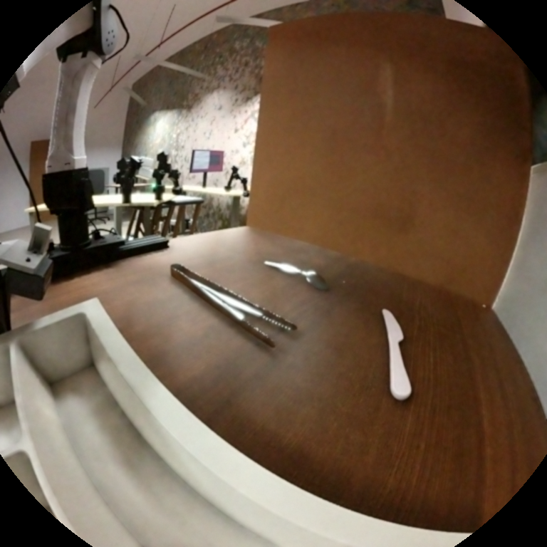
how far away is the point at (182, 365) from the camera in this shot
(Unit: millimetres) -> 183
Quick one: the silver utensil located at (320, 285) nearer the lens than the plastic knife located at (398, 371)? (Y/N) -> N
The point at (291, 164) farther than the point at (477, 176) by? (Unit: millimetres) -> 272
The plastic knife located at (398, 371) to the silver utensil located at (320, 285), how far? (Unit: millimetres) -> 204
Please verify whether the lens is less than 200mm from the point at (473, 231). (Y/N) -> N
Need depth of the point at (204, 313) from the camera. (Unit: millimetres) -> 264
Could you figure out which of the point at (197, 201) and the point at (211, 449) is farther away? -> point at (197, 201)
